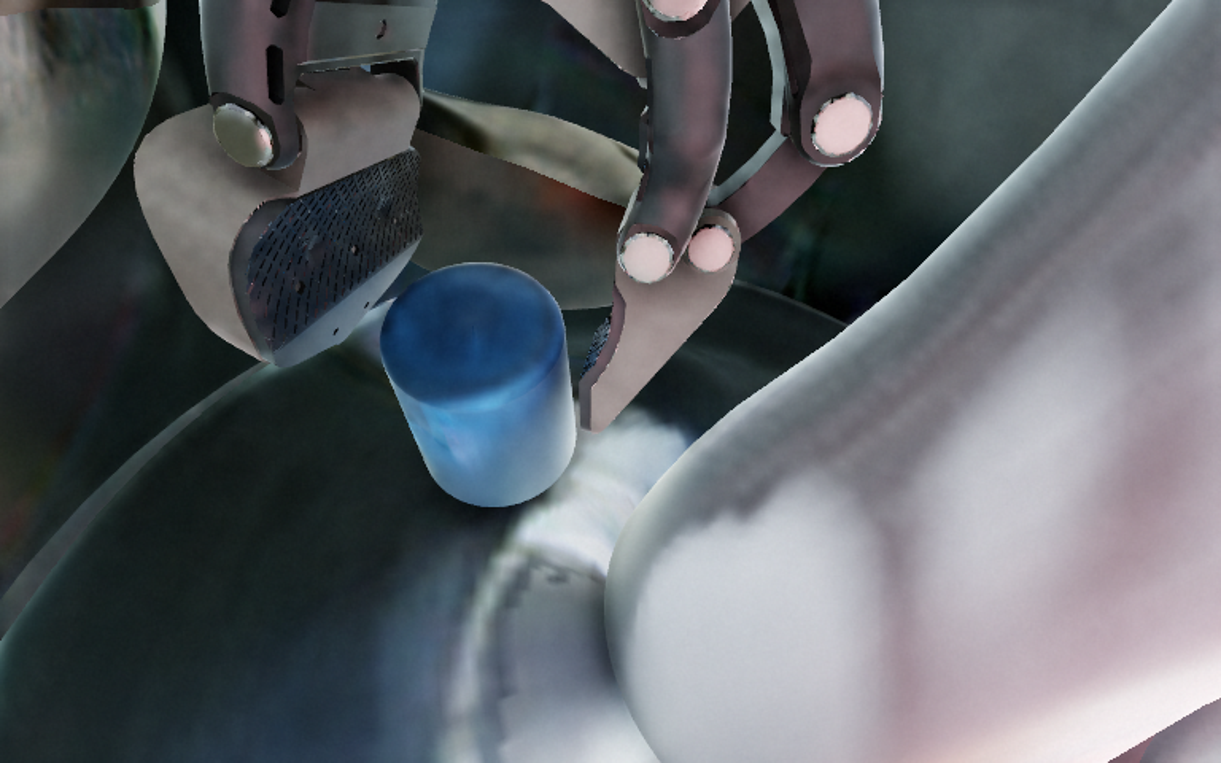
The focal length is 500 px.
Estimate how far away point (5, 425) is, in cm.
11.8
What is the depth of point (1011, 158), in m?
0.217
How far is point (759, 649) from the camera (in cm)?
9.8
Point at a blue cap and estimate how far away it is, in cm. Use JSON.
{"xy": [511, 423], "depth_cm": 10.9}
